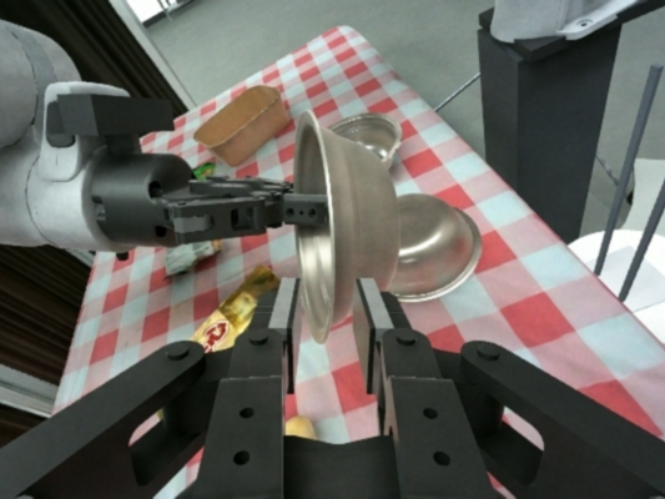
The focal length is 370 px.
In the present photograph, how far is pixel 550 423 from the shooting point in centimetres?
7.1

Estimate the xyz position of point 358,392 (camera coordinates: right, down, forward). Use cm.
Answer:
(2.2, 12.6, 32.8)

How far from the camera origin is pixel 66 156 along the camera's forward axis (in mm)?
254

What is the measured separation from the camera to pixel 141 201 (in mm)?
255

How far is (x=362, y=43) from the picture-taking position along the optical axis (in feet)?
2.50

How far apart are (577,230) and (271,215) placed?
2.723ft

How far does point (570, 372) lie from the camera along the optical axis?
284 mm

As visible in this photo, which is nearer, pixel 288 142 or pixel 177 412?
pixel 177 412

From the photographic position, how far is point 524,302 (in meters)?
0.33

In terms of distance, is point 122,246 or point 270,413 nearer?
point 270,413

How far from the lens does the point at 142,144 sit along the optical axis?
862 millimetres

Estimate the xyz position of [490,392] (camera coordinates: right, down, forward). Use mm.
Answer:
(34, 31, 83)

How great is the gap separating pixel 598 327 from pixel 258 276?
304 mm

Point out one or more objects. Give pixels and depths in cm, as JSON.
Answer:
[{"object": "steel bowl", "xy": [373, 218], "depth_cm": 17.6}, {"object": "brown paper box", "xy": [262, 116], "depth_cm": 61.9}]

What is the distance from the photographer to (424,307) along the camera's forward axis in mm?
356

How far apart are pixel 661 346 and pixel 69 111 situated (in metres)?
0.44

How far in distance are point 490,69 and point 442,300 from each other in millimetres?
481

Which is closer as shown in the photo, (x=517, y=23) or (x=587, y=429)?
(x=587, y=429)
